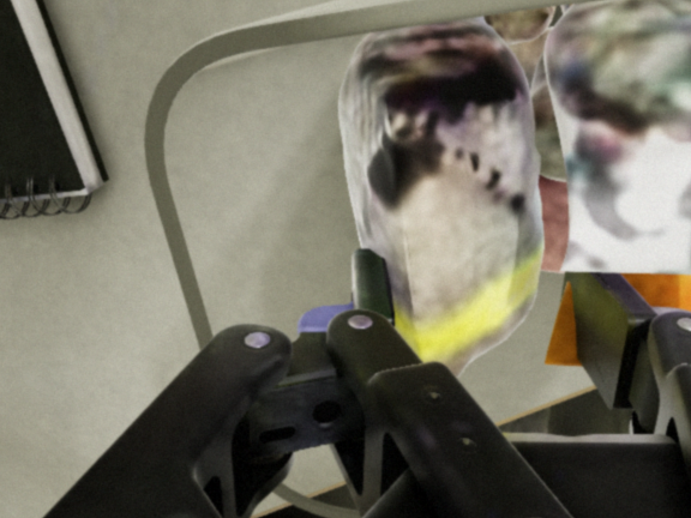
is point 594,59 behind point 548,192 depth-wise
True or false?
False.
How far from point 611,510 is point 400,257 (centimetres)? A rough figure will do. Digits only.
7
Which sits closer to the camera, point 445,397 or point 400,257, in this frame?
point 445,397
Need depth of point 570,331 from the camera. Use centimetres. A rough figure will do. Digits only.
16
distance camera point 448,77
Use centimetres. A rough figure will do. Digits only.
13
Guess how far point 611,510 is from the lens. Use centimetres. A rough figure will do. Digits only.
8
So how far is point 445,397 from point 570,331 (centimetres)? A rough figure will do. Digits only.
8
